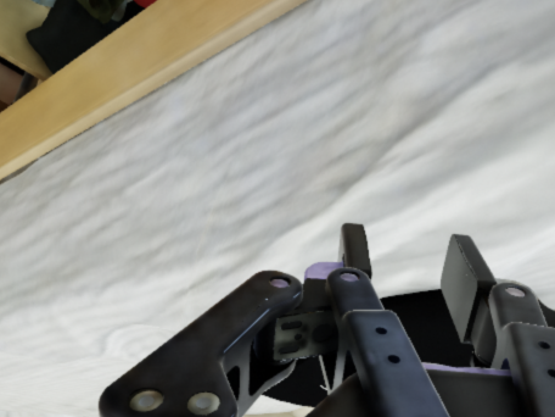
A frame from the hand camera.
estimated depth of point (x=269, y=416)	1.32m
estimated depth of point (x=135, y=178)	0.48m
estimated depth of point (x=374, y=137)	0.32m
estimated depth of point (x=388, y=88)	0.32m
estimated depth of point (x=34, y=294)	0.54m
estimated depth of point (x=330, y=337)	0.13m
depth to point (x=76, y=74)	0.63m
